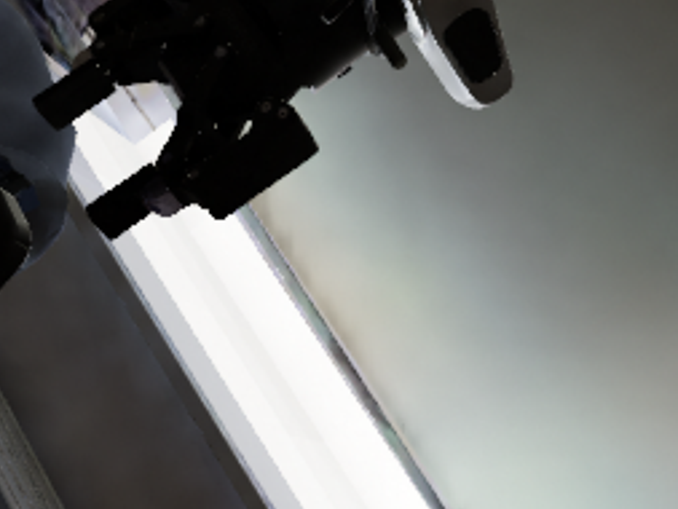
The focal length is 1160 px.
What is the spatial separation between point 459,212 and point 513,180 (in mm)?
80

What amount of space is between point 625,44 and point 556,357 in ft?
1.367

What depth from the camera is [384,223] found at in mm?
1525

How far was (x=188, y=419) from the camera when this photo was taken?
3.740ft

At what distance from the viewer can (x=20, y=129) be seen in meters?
0.678

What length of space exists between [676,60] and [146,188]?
3.641 feet

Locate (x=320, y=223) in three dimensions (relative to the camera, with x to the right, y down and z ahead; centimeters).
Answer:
(-2.5, -4.1, 154.7)

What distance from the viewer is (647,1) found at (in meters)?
1.501

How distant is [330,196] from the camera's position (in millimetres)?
1552

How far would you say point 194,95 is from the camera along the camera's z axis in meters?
0.522

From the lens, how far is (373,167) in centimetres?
154.6

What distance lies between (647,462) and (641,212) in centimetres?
30.7

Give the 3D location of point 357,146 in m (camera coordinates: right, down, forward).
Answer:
(0.025, -0.146, 1.558)

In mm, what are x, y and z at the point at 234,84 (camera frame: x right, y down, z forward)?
(-47, -77, 526)

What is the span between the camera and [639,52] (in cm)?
149.0

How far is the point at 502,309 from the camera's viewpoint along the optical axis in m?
1.463
